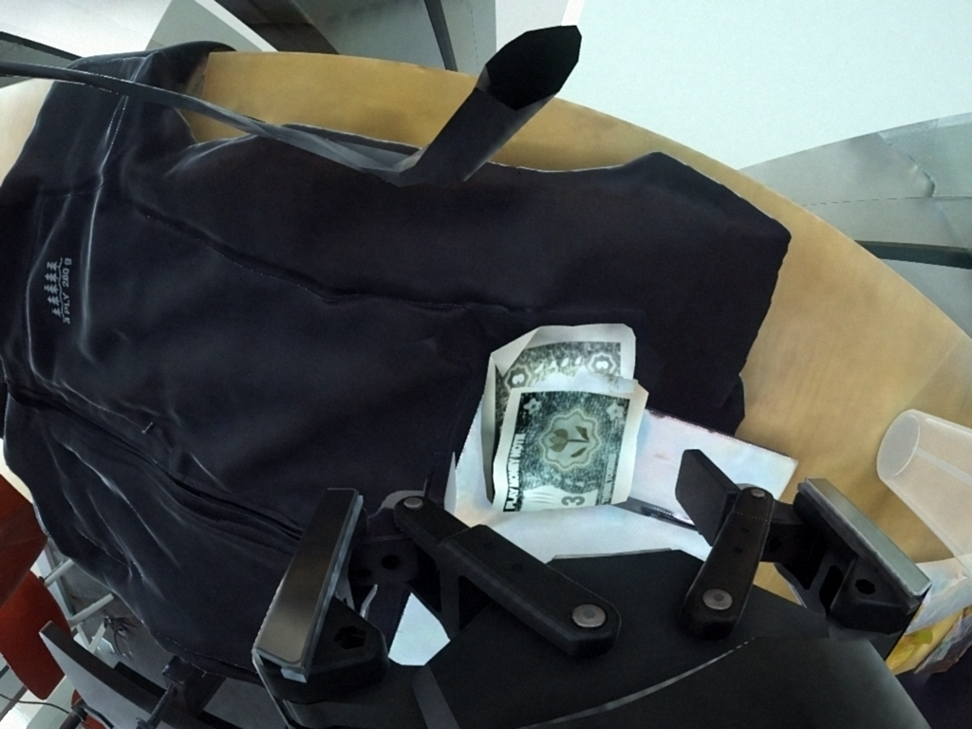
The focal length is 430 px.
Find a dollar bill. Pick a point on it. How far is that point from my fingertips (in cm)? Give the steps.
Where the fingertips would meet: at (568, 459), depth ≈ 16.5 cm
Dollar bill: at (582, 424), depth ≈ 19.2 cm
Forward = object depth - fingertip depth = 19.2 - 16.5 = 2.7 cm
Right of the fingertips ≈ 1.2 cm
Down from the fingertips ≈ -1.0 cm
Total distance = √(forward² + right² + down²) = √(2.7² + 1.2² + (-1.0)²) = 3.1 cm
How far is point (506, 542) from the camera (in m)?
0.086
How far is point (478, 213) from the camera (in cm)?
18.0
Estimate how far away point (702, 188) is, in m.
0.152
